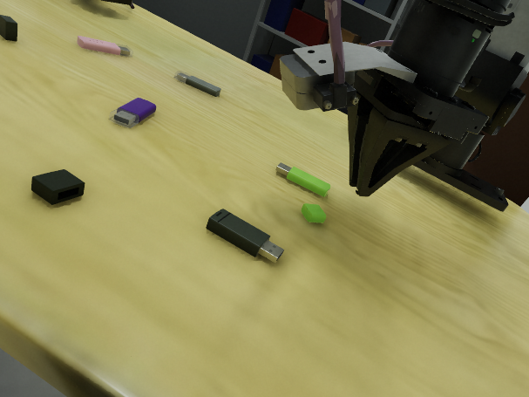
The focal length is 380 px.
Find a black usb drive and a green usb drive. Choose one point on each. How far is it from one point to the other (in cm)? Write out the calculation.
Black usb drive: pixel (216, 223), depth ≈ 23.9 cm
Green usb drive: pixel (286, 169), depth ≈ 35.1 cm
Difference across the image ≈ 5.8 cm
Depth difference = 35.1 − 23.9 = 11.2 cm
Total distance = √(difference across the image² + depth difference²) = √(5.8² + 11.2²) = 12.6 cm
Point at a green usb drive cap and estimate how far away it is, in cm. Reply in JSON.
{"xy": [315, 216], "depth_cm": 30.2}
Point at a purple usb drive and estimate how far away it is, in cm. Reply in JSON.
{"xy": [137, 106], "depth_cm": 33.2}
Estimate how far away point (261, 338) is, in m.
0.190
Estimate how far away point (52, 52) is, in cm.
37.4
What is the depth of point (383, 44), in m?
0.481
